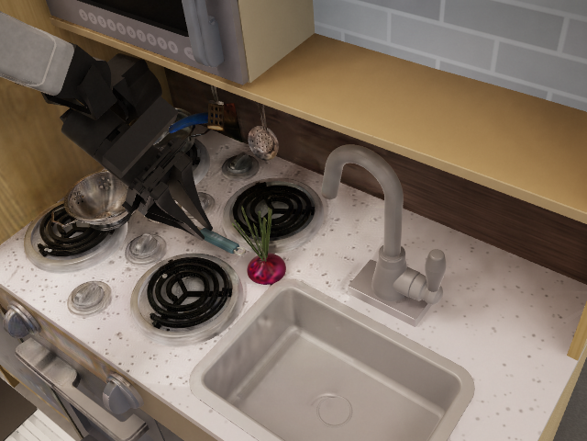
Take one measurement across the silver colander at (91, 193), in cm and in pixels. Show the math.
True size: about 7.4 cm
Opposite edges: (91, 173), (91, 227)
Size in pixels = 227 - 173 = 54 px
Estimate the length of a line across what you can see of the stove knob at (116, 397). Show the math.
True size: about 3.5 cm
Opposite edges: (106, 407), (127, 387)
Size in pixels = sqrt((127 - 106)^2 + (407 - 387)^2) = 29 px
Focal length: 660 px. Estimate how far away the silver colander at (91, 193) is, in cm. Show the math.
Depth = focal length * true size / size in pixels = 660 * 7.4 / 54 = 90.4 cm
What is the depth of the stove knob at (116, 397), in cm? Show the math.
Depth = focal length * true size / size in pixels = 660 * 3.5 / 29 = 79.7 cm
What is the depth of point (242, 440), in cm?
65.9
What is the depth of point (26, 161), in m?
0.87
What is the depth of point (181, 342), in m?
0.74
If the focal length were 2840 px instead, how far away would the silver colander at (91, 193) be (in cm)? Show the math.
Depth = focal length * true size / size in pixels = 2840 * 7.4 / 54 = 389.2 cm
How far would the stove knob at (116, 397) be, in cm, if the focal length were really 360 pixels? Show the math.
Depth = focal length * true size / size in pixels = 360 * 3.5 / 29 = 43.4 cm
